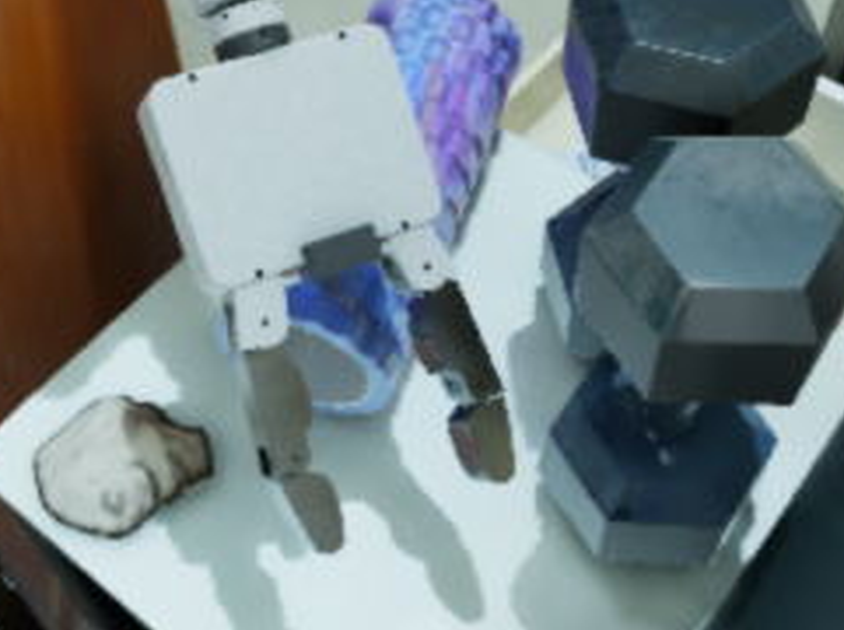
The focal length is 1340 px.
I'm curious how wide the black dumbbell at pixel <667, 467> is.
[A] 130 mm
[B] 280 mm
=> [A]
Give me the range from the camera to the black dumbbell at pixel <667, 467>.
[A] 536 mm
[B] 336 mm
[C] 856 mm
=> [C]
